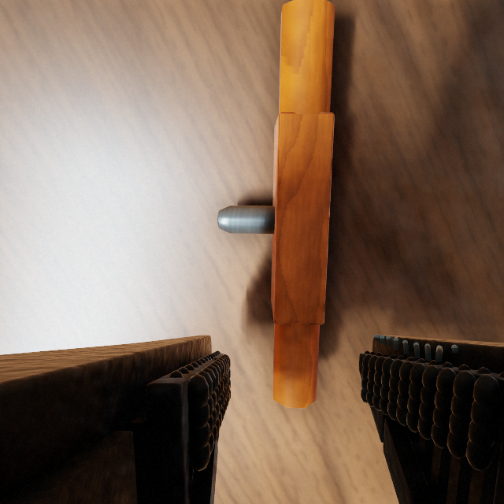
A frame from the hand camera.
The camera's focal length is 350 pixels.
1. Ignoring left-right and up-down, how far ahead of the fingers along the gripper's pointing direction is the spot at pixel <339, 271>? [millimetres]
Estimated 19 millimetres.
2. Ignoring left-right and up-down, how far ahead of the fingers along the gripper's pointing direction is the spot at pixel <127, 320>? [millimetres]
Estimated 20 millimetres.
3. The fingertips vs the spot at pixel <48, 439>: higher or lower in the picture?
In the picture, the fingertips appear higher than the spot at pixel <48, 439>.
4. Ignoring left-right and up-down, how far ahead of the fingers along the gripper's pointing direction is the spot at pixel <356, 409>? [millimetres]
Estimated 19 millimetres.
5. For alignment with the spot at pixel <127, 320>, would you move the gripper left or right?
That's left.
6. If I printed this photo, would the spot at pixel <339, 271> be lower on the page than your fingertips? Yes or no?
No.
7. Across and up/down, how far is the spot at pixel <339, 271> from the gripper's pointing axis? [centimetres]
The gripper should go 1.5 centimetres to the right and 1.8 centimetres up.
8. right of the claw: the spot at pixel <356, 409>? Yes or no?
Yes.
